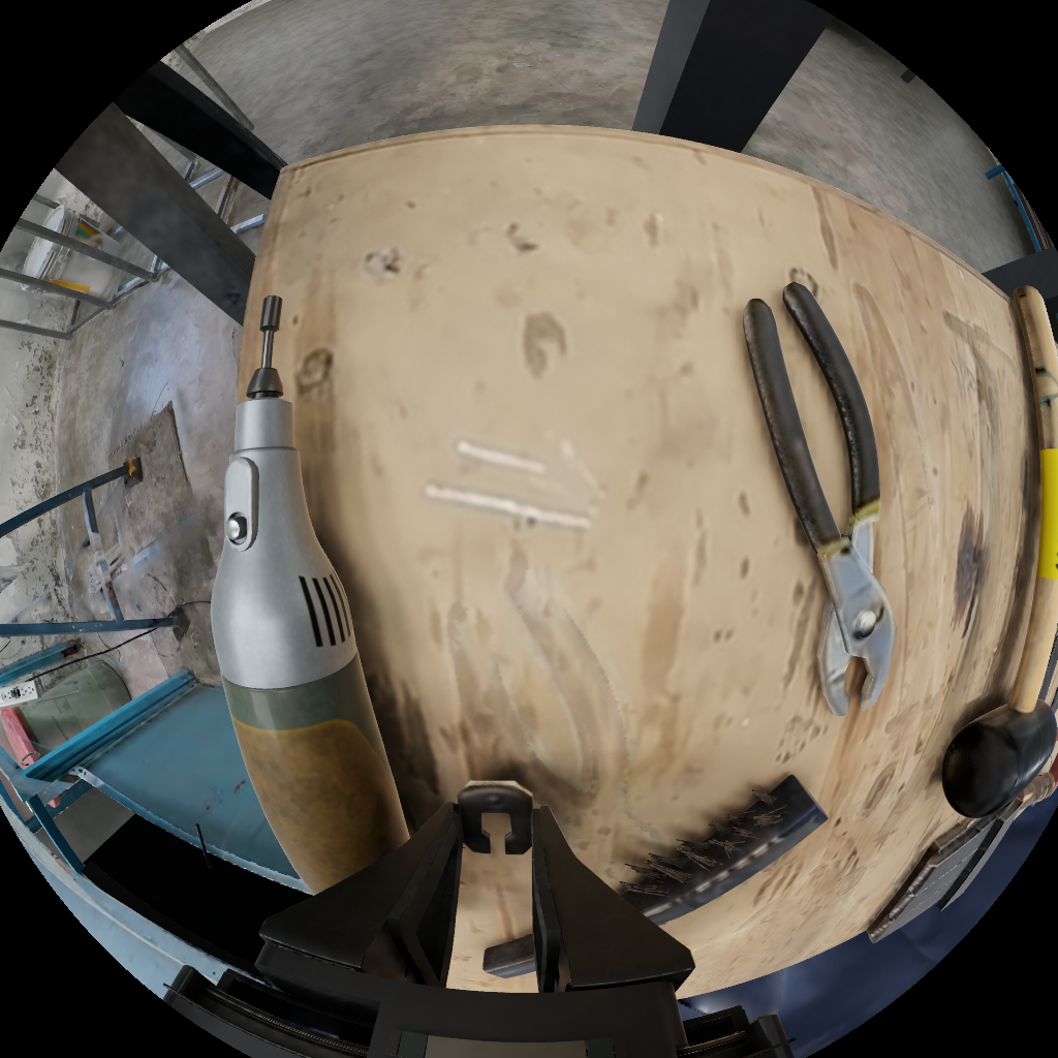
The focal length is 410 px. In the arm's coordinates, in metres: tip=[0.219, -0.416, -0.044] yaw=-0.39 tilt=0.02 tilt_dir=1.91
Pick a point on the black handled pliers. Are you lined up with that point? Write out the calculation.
Black handled pliers: at (848, 621)
Spot straight below the gripper: (500, 786)
Offset right in the picture ≈ 0.119 m
Offset up in the picture ≈ 0.063 m
Picture right, in the arm's axes = (cos(yaw), sin(yaw)) = (cos(-0.39), sin(-0.39)) = (0.925, -0.380)
Picture up, in the arm's axes = (-sin(yaw), cos(yaw)) = (0.380, 0.925)
Move = offset right * picture right + offset up * picture up = 0.119 * (0.925, -0.380) + 0.063 * (0.380, 0.925) = (0.134, 0.013) m
Goal = tip + move = (0.219, -0.416) + (0.134, 0.013) = (0.353, -0.403) m
Length of the move = sqrt(0.134^2 + 0.013^2) = 0.135 m
Lined up (within 0.02 m)? 0.135 >= 0.02, so no
